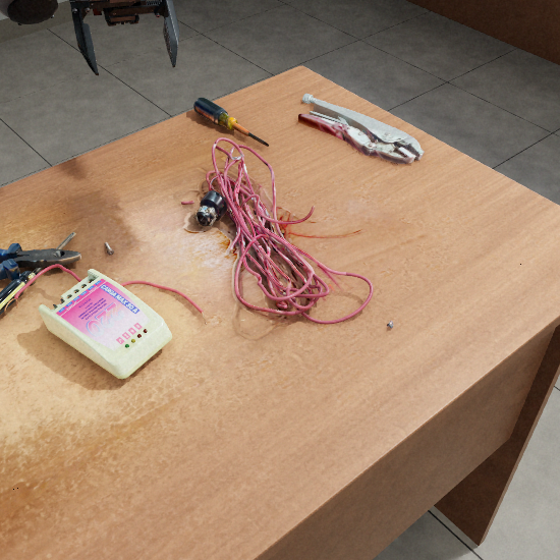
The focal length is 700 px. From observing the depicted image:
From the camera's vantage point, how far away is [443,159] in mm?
961

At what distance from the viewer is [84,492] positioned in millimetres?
593

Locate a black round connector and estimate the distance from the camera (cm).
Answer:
[216,208], 83.8 cm

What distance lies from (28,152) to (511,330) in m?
1.96

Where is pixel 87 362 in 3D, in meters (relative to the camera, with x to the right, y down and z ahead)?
(-0.192, 0.083, 0.698)

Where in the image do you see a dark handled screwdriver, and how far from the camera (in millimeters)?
[212, 114], 1008 millimeters

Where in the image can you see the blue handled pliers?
(18, 260)

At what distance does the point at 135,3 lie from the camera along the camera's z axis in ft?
2.75

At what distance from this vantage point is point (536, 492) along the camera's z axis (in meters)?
1.41

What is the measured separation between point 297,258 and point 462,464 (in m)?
0.44

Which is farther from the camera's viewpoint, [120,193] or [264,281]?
[120,193]

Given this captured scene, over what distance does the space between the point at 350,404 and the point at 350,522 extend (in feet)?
0.72

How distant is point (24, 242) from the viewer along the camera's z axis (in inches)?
32.81

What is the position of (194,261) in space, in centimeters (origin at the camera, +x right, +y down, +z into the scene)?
(-9.8, -2.1, 81.0)

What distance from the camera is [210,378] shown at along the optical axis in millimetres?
684

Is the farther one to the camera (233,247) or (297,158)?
(297,158)

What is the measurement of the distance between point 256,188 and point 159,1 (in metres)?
0.25

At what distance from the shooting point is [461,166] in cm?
94.9

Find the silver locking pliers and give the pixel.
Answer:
[364,136]

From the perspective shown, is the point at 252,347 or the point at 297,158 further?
the point at 297,158

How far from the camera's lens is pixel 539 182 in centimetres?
219.1
